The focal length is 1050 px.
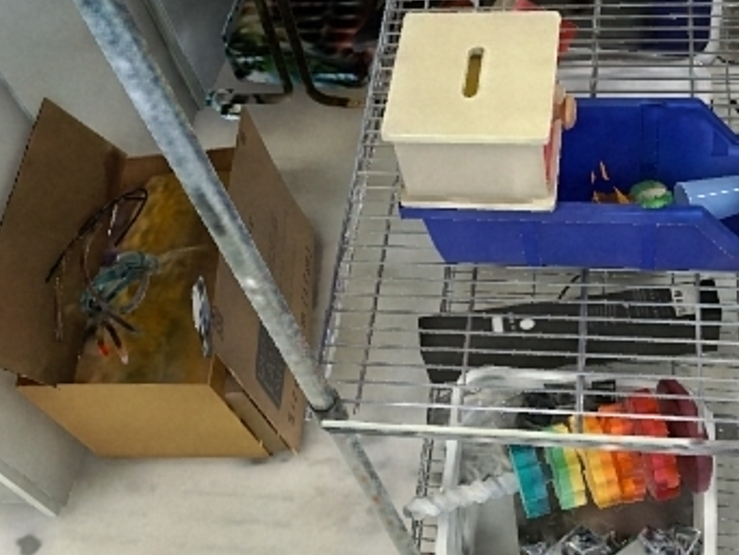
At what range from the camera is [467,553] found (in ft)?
4.97

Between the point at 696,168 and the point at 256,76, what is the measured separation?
4.073 feet

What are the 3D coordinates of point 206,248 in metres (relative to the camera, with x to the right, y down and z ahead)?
(-0.271, -0.050, 1.778)

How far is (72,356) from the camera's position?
167.4 cm

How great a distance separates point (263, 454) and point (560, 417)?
56.6 cm

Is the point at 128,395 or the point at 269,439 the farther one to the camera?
the point at 269,439

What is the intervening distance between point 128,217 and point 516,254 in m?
0.97

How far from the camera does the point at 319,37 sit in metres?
2.08

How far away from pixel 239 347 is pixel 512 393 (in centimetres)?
40.7

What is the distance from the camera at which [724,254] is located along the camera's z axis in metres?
1.01

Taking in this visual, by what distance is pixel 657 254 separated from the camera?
1037 millimetres

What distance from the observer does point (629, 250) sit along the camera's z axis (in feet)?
3.40

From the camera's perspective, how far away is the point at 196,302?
1.45 m

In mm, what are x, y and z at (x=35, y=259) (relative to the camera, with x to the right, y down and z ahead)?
(-510, -30, 1647)

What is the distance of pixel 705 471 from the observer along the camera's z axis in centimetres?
133.6

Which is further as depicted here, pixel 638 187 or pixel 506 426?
pixel 506 426

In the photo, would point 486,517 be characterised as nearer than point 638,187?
No
